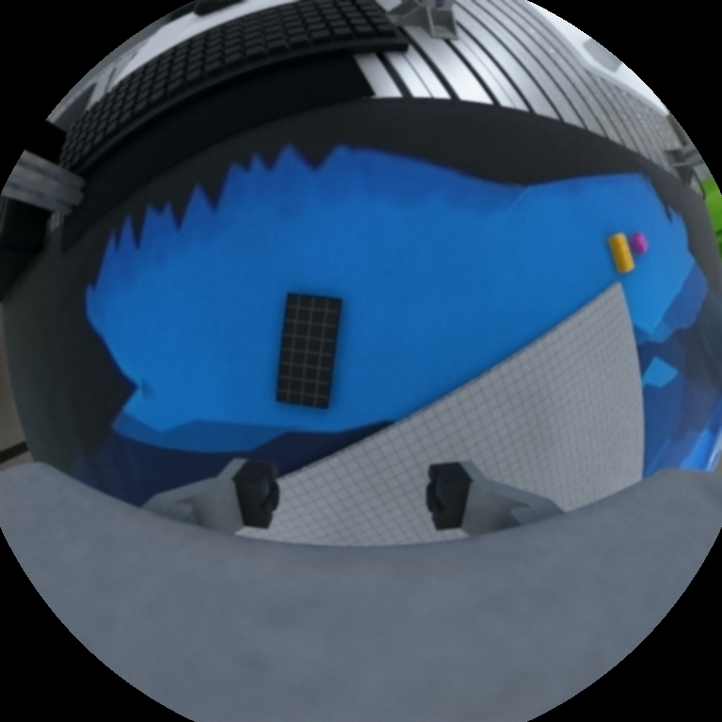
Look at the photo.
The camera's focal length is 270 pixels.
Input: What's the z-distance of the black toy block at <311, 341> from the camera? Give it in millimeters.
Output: 150
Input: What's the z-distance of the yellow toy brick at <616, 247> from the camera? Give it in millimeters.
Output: 143
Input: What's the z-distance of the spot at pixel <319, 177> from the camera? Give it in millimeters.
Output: 143
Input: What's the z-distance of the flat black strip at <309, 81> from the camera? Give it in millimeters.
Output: 129
